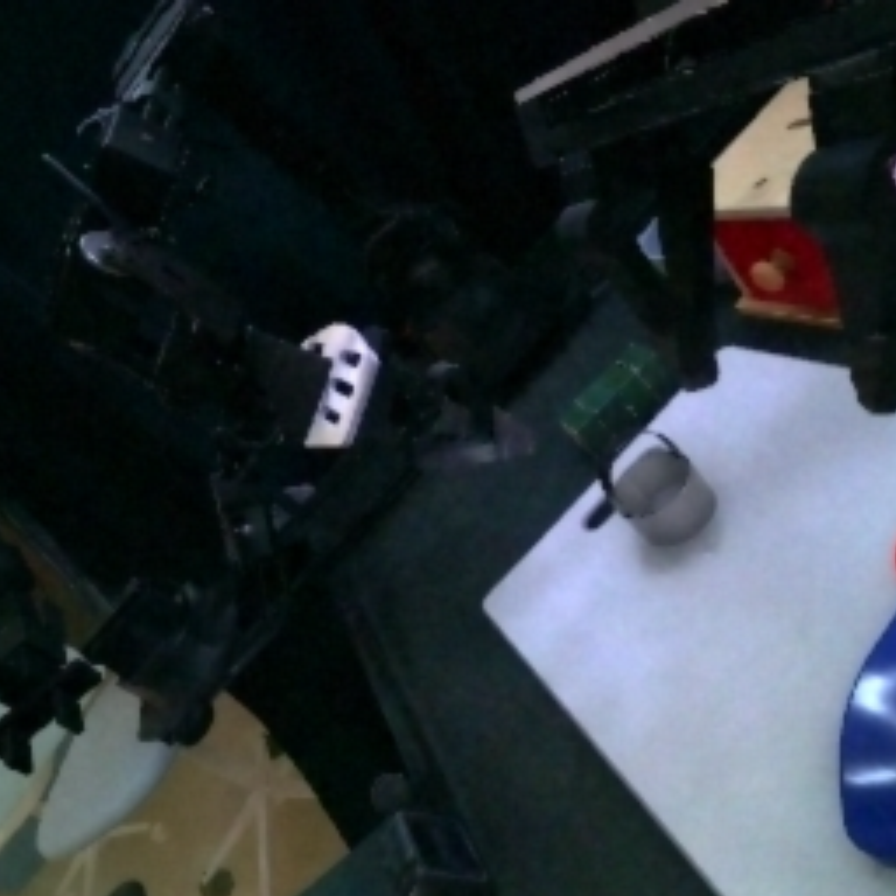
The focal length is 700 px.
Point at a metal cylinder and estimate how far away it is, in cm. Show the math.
Position in the image: (680, 526)
Edge pixels: (609, 443), (699, 533)
Size in the image = √((699 - 609)² + (533 - 443)²) = 127 px
True size ≈ 8.1 cm
Depth = focal length × true size / size in the image = 700 × 8.1 / 127 = 44.6 cm
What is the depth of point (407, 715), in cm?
54.6
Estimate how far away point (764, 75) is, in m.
0.16
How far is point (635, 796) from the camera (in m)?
0.36
